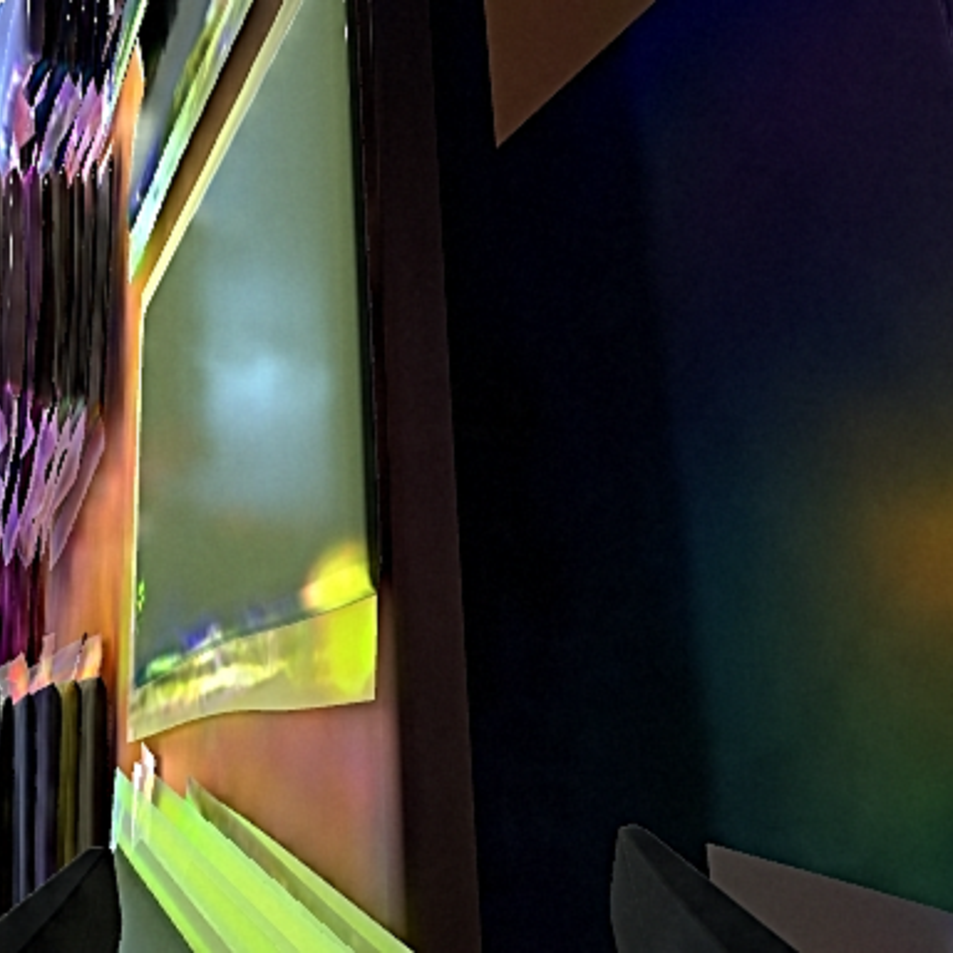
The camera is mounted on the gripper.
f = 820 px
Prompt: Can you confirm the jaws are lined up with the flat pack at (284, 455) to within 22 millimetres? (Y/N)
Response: N

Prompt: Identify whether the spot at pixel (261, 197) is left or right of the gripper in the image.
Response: left

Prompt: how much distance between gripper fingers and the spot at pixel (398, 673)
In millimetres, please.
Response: around 150 millimetres

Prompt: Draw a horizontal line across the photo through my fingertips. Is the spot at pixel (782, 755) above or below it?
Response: above

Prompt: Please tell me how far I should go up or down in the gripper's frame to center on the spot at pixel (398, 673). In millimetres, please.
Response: 58 millimetres down

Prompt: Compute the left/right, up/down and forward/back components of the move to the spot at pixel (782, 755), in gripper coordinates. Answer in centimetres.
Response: 21.2 centimetres to the right, 19.5 centimetres down, 27.4 centimetres forward

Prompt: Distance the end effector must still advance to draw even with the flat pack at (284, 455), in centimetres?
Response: around 21.9 centimetres

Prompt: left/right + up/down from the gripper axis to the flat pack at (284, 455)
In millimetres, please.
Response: 35 millimetres to the left, 13 millimetres down

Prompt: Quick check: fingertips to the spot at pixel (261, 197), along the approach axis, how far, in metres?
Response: around 0.304 metres

